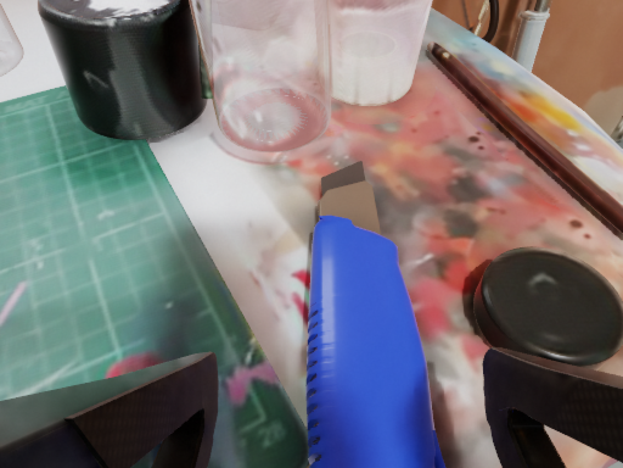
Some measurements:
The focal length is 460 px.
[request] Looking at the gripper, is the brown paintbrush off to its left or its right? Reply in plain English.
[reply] To line up with the brown paintbrush, the gripper must shift right.
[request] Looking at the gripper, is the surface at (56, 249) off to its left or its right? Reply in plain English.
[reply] To line up with the surface at (56, 249), the gripper must shift left.
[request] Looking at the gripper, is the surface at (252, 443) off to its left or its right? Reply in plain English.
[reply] To line up with the surface at (252, 443), the gripper must shift left.
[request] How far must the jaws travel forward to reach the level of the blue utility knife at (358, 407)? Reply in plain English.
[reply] The approach depth from the fingertips to the blue utility knife is about 0.006 meters.
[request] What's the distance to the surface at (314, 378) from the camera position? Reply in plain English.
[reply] Relative to the camera, the surface at (314, 378) sits at a depth of 0.124 meters.
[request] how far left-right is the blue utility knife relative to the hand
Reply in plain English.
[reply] Taken left-right from the claw, the blue utility knife is located 0.003 meters right.
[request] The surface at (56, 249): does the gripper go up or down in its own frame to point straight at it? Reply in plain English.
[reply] In the gripper's frame, pointing straight at the surface at (56, 249) requires the gripper to move up.
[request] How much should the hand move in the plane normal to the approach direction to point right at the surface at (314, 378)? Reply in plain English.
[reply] The in-plane displacement from the gripper axis to the surface at (314, 378) amounts to 0.008 meters left and 0.011 meters down.
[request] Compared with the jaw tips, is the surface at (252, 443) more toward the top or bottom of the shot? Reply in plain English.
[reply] The surface at (252, 443) is nearer the bottom of the shot than the jaw tips.
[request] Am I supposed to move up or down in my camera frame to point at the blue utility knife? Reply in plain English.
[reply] To point straight at the blue utility knife, the robot's hand shifts in its camera picture down.
